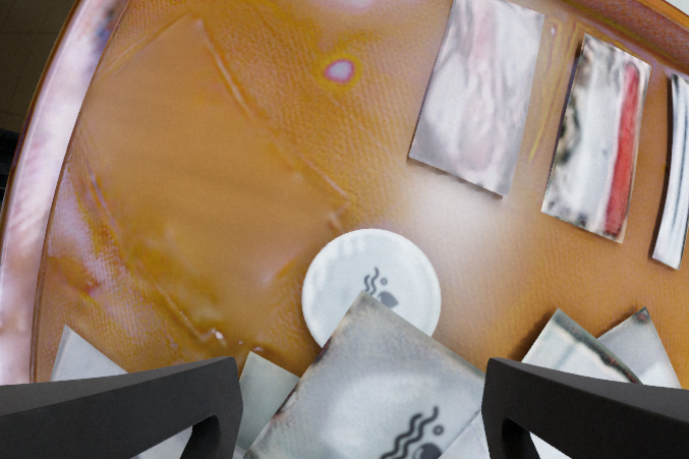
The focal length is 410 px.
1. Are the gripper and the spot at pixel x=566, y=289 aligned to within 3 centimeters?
No
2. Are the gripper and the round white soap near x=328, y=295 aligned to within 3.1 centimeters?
Yes
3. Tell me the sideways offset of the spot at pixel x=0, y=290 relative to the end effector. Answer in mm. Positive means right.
-144
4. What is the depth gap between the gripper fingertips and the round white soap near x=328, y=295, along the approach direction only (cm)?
4.1
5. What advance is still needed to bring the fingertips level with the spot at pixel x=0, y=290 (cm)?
3.1
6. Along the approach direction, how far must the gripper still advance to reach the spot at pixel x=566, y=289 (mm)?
48
